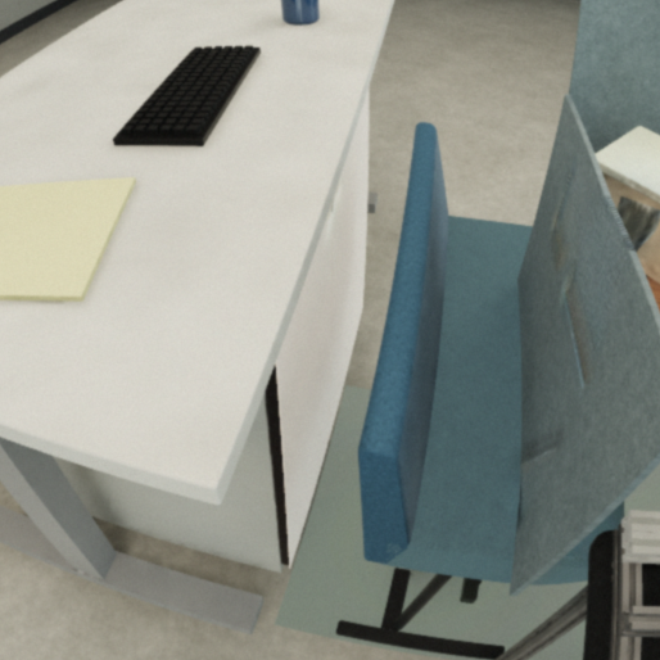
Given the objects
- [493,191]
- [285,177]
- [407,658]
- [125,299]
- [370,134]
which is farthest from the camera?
[370,134]

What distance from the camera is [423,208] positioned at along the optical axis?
72.8cm

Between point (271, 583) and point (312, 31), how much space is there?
1.060 m

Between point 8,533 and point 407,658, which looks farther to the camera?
point 8,533

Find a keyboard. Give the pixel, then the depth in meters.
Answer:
(184,118), 0.721 meters

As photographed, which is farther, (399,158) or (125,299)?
(399,158)

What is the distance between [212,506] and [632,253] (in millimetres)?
702

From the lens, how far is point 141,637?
0.926 m

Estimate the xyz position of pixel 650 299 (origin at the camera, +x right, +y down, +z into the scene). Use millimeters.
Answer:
(252, -17, 410)

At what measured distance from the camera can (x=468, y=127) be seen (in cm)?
225.5

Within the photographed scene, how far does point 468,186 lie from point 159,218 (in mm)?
1549

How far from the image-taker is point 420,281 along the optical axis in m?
0.637

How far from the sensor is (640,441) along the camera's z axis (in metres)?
0.383

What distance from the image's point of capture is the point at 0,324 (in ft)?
1.569

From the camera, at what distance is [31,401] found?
419 millimetres

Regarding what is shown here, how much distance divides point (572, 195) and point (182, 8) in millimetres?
1071

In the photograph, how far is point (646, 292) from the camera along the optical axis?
1.364ft

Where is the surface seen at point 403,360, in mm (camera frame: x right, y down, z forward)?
(71, 29, 555)
